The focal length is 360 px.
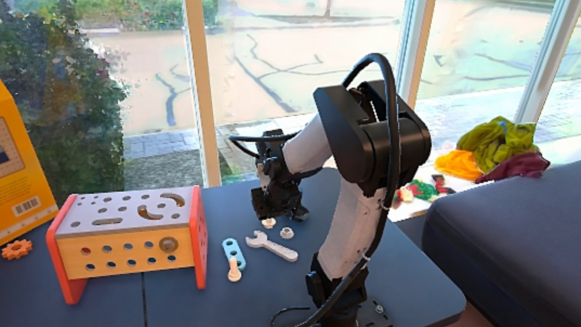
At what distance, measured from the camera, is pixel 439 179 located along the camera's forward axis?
1760mm

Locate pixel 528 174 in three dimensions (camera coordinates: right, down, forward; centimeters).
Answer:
(110.2, 5.4, 163.5)

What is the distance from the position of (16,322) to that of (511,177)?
6.097ft

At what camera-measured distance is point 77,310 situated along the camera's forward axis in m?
0.647

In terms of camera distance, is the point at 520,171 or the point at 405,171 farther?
the point at 520,171

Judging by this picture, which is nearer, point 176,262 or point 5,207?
point 176,262

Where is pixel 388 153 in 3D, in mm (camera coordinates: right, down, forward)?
(104, -10, 375)

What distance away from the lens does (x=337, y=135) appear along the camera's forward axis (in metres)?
0.405

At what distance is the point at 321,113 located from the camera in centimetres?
42.7

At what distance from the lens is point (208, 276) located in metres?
0.723

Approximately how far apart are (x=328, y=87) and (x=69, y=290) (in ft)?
1.909

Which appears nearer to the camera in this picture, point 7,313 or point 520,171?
point 7,313

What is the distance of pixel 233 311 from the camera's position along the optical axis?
648mm

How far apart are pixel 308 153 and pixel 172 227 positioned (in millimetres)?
287

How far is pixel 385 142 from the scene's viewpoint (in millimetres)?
375

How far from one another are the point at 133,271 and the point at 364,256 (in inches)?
16.82

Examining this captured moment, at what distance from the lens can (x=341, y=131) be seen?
395mm
